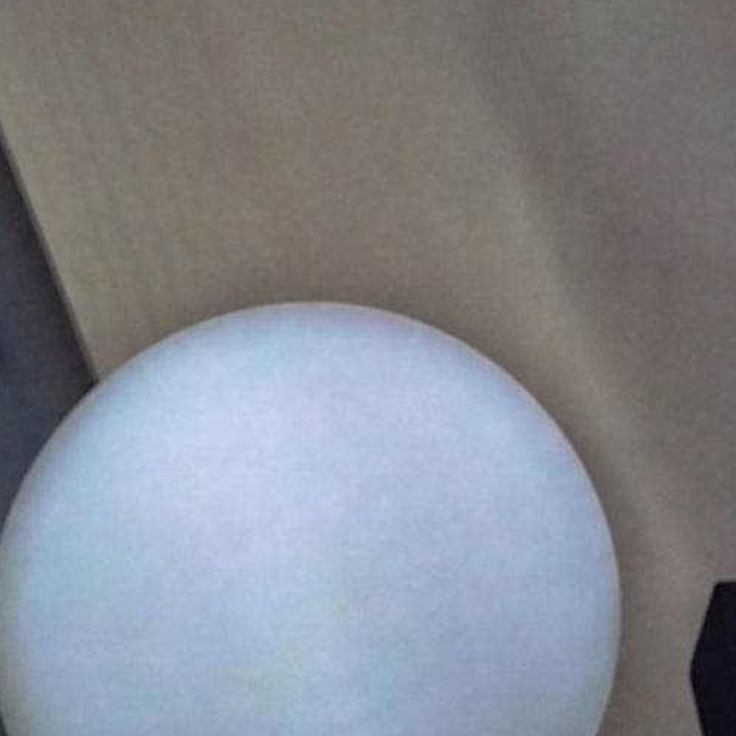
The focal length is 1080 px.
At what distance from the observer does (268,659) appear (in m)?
0.103

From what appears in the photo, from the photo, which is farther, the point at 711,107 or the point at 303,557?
the point at 711,107

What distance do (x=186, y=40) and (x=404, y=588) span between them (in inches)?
3.11

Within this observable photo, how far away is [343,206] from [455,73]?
0.023 meters

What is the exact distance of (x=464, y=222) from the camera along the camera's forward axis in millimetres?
144

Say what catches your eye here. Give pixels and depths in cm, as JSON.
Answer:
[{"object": "white rounded disc", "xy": [382, 581], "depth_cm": 10.4}]

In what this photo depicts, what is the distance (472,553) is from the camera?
10.5 centimetres

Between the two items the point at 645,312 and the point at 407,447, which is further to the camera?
the point at 645,312

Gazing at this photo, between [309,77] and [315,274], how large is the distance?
0.026 metres

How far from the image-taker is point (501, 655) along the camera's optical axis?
0.105m

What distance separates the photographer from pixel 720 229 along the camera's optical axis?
0.146 metres

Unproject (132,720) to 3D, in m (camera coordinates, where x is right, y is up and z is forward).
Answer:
(-0.023, -0.034, 0.102)

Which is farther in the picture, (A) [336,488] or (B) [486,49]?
(B) [486,49]

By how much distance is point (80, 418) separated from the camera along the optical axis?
0.106 m

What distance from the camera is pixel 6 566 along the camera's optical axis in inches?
4.10

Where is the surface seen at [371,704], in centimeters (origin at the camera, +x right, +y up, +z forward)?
(0.0, -3.3, 10.4)

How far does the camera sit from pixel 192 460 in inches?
4.08

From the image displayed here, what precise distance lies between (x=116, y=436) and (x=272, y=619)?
2.4 cm
